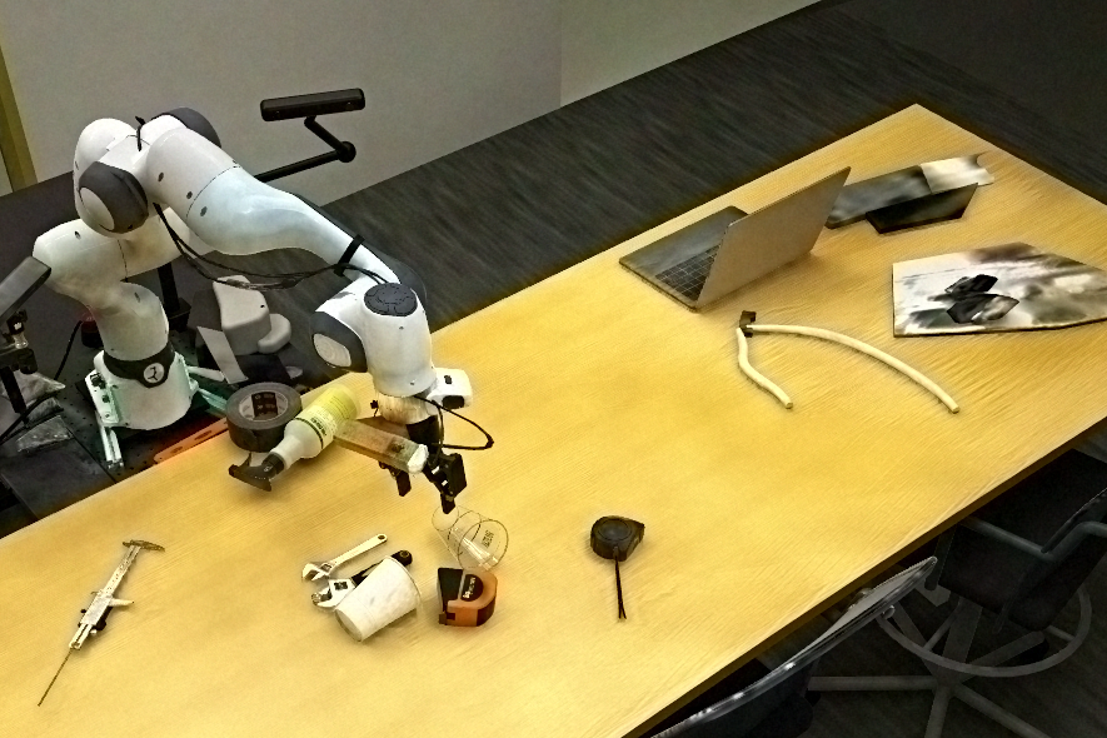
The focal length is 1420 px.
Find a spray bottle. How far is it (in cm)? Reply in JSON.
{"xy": [333, 412], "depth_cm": 232.7}
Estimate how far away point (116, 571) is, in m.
2.15
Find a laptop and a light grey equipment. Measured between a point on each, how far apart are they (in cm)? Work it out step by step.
Laptop: pixel (732, 244), depth ≈ 248.8 cm
Light grey equipment: pixel (227, 313), depth ≈ 270.3 cm
Offset across the image ≈ 93.1 cm
Depth offset = 270.3 − 248.8 = 21.5 cm
Distance = √(offset across the image² + depth offset²) = √(93.1² + 21.5²) = 95.6 cm
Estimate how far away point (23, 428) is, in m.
2.54
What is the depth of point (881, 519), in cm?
221.7
